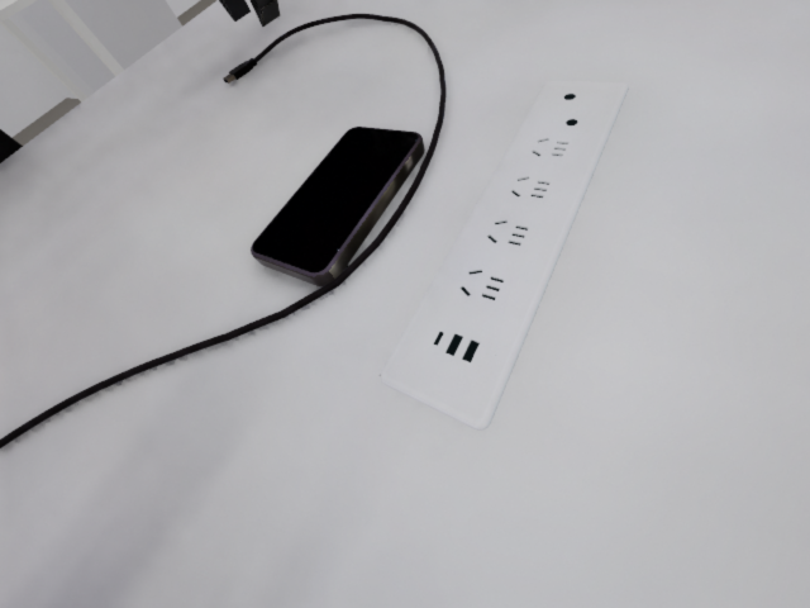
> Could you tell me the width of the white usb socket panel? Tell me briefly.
Looks like 0.064 metres.
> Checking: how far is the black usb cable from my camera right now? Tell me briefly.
0.237 metres.
